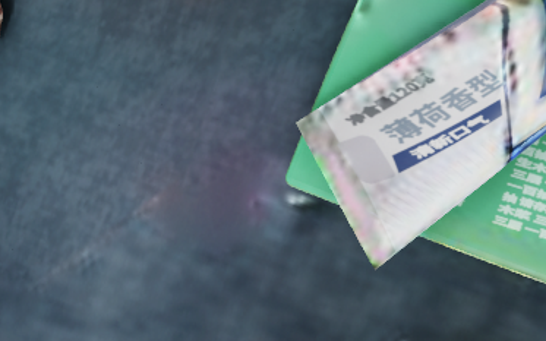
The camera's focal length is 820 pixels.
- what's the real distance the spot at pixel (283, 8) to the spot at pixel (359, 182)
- 0.115 m
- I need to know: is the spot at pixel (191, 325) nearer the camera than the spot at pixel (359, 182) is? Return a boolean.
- false
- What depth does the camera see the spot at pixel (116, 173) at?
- 0.382 m
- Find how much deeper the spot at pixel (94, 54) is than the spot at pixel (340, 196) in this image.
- 0.101 m
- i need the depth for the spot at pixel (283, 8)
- 0.365 m
